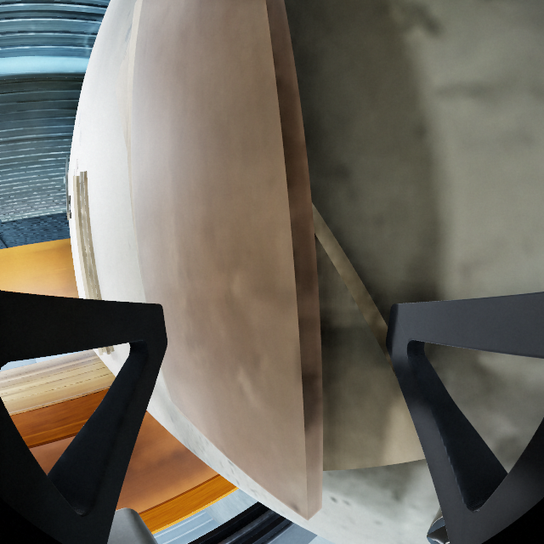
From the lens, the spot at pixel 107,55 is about 41.9 cm away.
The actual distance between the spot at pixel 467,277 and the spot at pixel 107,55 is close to 73.6 cm.
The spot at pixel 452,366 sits 7.5 cm from the camera.
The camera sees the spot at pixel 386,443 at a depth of 8.4 cm.
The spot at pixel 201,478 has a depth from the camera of 75.7 cm.
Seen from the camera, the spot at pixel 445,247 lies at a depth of 7.3 cm.
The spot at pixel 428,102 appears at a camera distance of 6.6 cm.
